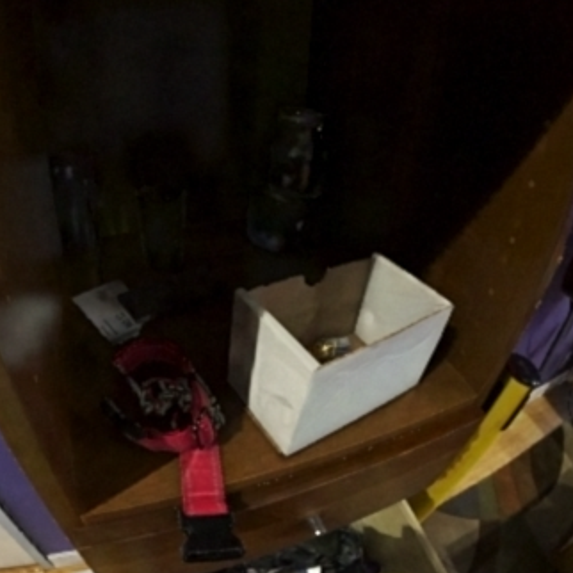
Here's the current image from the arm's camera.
How far away from the viewer does the spot at pixel (164, 536) sit in mm? ~203 mm.
What distance separates the white open box at (372, 317) from the camera in mm? ~348 mm.
Estimate the camera's range to the spot at pixel (509, 506). Give it in mm. ~1390 mm.
Hey, which is nearer the camera, the pink collar at (210, 508) or the dark rounded container at (271, 228)? The pink collar.
Depth estimate for the spot at pixel (73, 185), please. Give it in mm. ~402 mm.
i need the depth for the spot at pixel (257, 308)
Give it in mm. ~241 mm.
Which is the more distant of the spot at pixel (529, 266) and the spot at pixel (178, 0)? The spot at pixel (178, 0).
